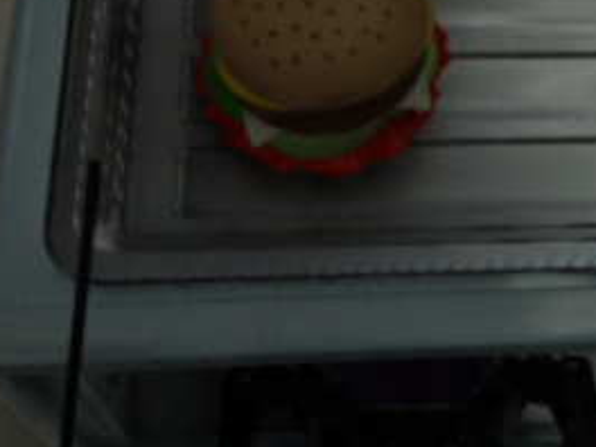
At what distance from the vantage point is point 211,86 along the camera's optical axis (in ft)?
1.148

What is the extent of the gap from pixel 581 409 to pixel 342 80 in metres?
0.169

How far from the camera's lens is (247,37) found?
31.2 centimetres

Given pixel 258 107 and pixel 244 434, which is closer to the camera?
pixel 258 107

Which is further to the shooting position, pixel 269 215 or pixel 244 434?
pixel 244 434

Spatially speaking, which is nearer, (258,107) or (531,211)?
(258,107)

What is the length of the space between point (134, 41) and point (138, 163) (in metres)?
0.049

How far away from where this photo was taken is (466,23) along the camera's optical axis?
0.384 meters

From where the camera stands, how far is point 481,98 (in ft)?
1.215

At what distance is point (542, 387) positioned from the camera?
41.7 cm

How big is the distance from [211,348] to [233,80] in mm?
81

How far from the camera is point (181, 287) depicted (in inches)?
13.37

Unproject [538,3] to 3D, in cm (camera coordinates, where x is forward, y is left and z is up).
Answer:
(38.6, -8.8, 8.1)

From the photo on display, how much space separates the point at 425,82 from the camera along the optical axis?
0.337 meters

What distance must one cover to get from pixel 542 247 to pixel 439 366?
10.7cm

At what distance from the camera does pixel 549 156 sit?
1.181ft

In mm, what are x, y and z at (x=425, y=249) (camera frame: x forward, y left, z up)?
(337, -40, -8)
